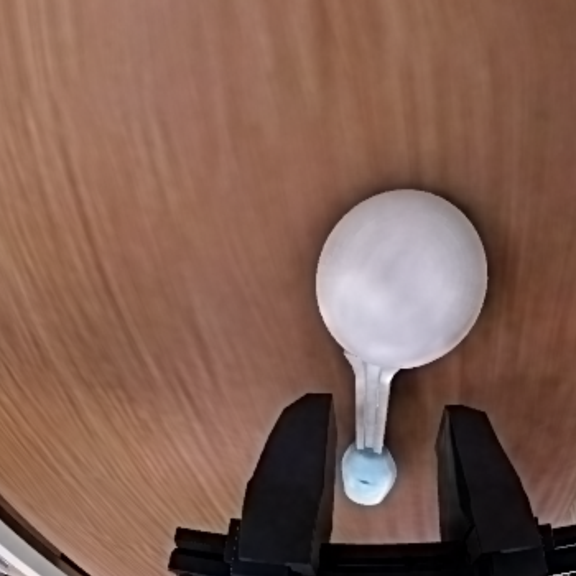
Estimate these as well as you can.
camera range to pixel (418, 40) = 79 mm
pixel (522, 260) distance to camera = 103 mm
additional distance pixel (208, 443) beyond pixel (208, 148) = 62 mm
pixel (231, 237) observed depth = 112 mm
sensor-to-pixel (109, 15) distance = 85 mm
